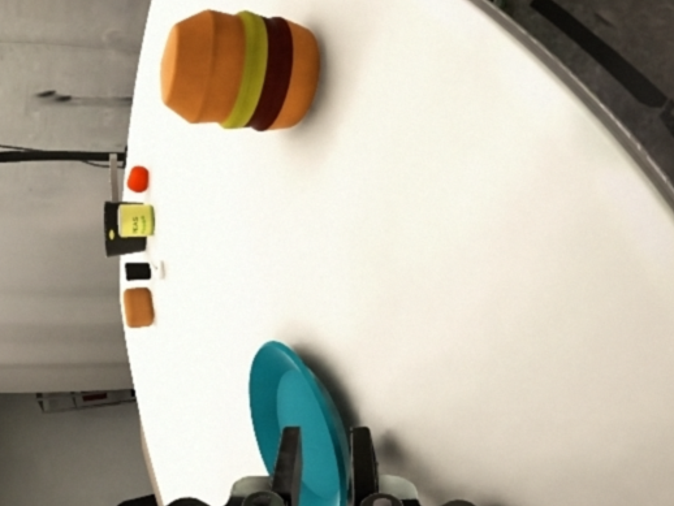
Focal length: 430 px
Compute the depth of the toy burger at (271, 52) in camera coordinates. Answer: 15.2 centimetres
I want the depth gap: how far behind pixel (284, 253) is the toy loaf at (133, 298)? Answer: 40.7 centimetres
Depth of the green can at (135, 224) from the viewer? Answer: 54.7 centimetres
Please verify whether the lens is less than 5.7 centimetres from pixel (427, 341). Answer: no
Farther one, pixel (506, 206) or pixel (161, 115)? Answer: pixel (161, 115)
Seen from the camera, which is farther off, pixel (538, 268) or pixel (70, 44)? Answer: pixel (70, 44)
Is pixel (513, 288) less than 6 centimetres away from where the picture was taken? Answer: no
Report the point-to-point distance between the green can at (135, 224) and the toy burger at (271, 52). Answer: 47.1 centimetres
